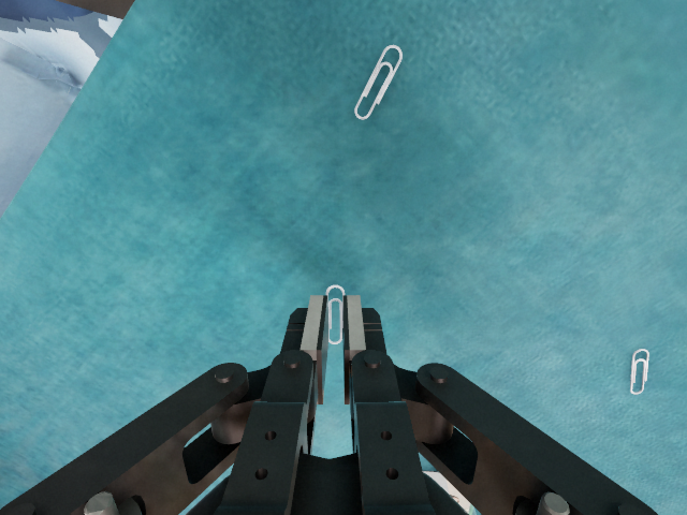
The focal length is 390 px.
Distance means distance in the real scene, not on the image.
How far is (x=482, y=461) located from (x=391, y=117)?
0.119 m

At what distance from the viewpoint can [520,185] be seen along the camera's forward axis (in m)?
0.160

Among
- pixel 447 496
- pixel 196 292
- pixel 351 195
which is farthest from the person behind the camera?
pixel 196 292

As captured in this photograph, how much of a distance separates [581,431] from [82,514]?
0.228 meters

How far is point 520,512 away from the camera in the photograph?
0.082m

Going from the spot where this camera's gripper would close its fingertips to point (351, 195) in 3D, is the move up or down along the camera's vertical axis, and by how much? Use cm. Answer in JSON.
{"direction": "up", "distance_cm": 5.2}

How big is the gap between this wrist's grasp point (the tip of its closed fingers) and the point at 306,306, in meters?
0.037

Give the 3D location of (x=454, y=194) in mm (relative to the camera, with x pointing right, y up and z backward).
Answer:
(46, 26, -163)

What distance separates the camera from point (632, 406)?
20.3 centimetres

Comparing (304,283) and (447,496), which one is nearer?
(447,496)

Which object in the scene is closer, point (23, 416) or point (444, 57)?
point (444, 57)

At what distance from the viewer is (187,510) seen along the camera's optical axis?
0.817 ft

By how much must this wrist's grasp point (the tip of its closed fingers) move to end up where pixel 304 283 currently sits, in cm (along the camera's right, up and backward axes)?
(-1.5, 1.4, -2.9)

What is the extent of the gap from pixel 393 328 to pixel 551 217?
8.5 centimetres

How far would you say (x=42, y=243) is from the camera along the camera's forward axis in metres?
0.178

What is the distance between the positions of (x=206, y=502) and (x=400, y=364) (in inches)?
5.23

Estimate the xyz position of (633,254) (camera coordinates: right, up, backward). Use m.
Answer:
(0.126, 0.001, -0.170)

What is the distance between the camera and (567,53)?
5.54 inches

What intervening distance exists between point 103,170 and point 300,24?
99 millimetres

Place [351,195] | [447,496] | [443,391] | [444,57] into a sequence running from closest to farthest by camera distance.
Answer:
[447,496], [443,391], [444,57], [351,195]

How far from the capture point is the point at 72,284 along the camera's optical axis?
186 millimetres

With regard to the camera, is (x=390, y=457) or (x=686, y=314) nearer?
(x=390, y=457)

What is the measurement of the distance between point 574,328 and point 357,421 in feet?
0.475

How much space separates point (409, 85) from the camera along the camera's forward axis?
0.147 meters

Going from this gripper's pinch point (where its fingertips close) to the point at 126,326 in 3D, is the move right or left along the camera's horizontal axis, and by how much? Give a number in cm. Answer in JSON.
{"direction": "left", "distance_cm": 10.4}

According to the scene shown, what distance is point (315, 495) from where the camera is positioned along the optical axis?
79 mm

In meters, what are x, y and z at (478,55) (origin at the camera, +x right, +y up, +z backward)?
(0.049, 0.073, -0.142)
